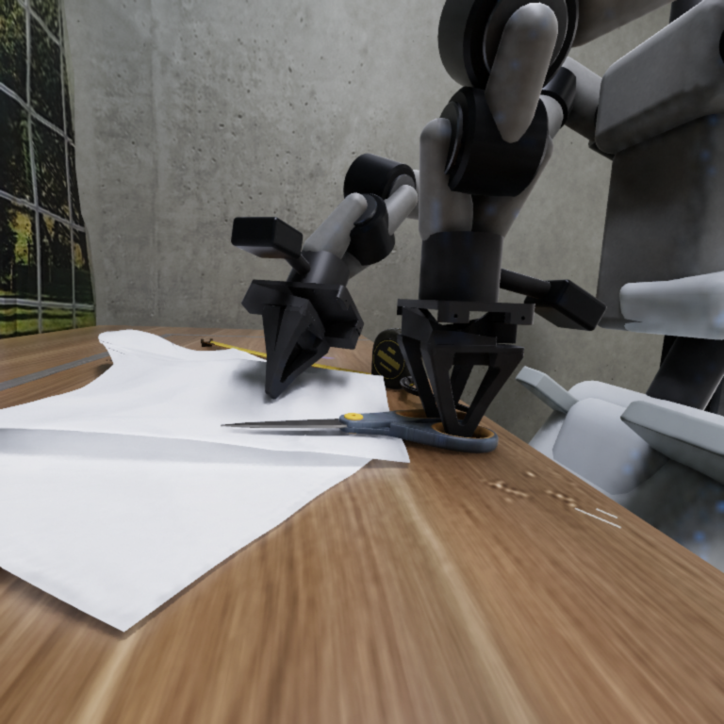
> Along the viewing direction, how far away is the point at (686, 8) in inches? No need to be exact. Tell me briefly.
Somewhere near 22 inches.
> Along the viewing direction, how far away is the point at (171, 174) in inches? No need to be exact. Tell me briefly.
Somewhere near 45 inches.
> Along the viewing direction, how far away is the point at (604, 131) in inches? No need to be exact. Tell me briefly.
Somewhere near 26 inches.
